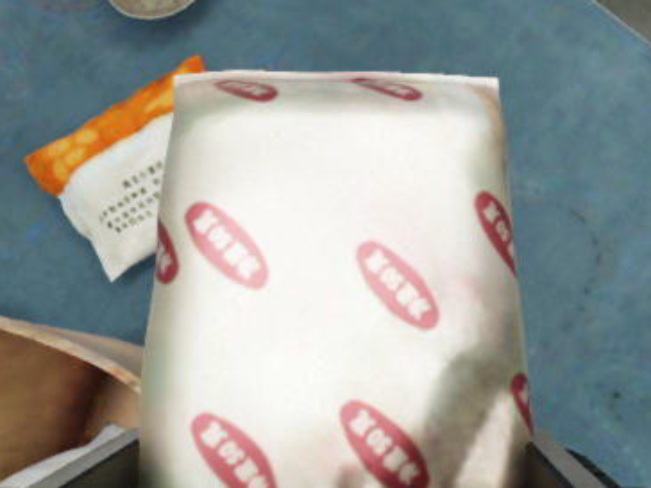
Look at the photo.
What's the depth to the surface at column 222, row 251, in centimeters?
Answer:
approximately 10.0 centimeters
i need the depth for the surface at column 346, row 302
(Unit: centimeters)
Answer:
approximately 9.5 centimeters
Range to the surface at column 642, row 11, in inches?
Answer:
approximately 45.7 inches
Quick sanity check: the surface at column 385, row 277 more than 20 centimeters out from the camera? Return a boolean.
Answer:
false
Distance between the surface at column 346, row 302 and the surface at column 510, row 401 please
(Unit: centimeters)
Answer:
approximately 3.8 centimeters
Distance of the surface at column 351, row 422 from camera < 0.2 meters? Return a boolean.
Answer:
true
